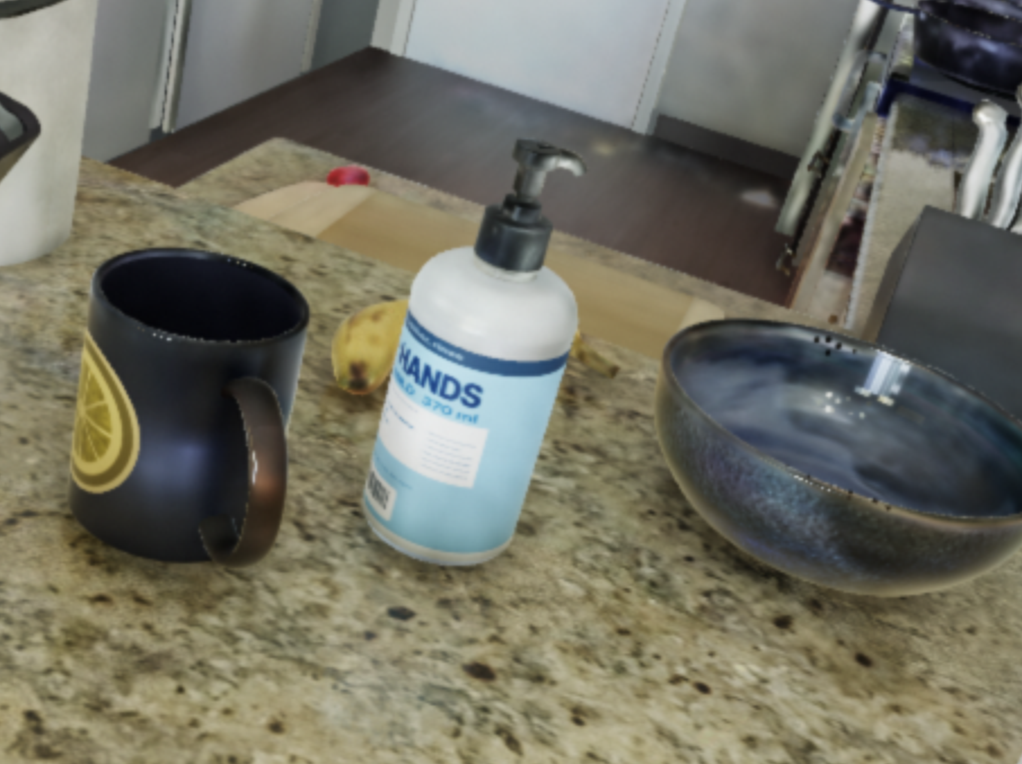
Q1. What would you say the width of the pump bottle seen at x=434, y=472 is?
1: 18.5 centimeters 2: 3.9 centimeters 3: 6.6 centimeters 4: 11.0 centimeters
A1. 3

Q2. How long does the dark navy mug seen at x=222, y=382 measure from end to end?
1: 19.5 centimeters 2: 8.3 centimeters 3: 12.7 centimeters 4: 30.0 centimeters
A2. 3

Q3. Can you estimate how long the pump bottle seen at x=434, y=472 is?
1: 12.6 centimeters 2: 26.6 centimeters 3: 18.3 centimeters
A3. 1

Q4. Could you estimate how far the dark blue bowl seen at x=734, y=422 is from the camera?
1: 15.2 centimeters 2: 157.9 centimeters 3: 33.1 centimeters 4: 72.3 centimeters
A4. 4

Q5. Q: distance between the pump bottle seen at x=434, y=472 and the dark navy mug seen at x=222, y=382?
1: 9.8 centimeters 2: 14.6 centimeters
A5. 1

